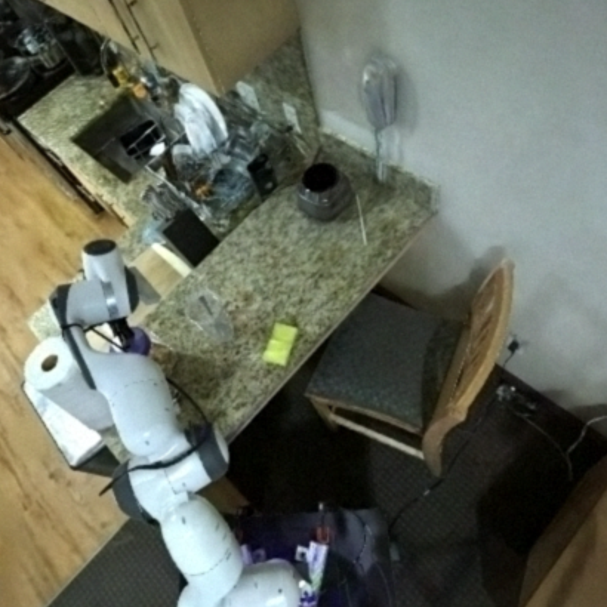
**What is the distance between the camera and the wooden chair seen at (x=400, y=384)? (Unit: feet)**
5.4 ft

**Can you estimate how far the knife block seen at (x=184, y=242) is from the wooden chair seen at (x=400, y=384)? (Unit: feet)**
2.8 ft

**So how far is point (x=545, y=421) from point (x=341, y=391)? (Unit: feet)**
3.2 ft

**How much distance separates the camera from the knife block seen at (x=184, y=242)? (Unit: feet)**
5.3 ft

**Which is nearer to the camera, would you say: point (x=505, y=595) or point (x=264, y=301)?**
point (x=264, y=301)

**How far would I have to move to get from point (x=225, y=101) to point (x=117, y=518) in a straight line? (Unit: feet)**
6.3 ft

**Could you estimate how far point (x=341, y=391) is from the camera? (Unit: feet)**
5.5 ft

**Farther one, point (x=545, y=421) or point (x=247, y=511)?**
point (x=545, y=421)

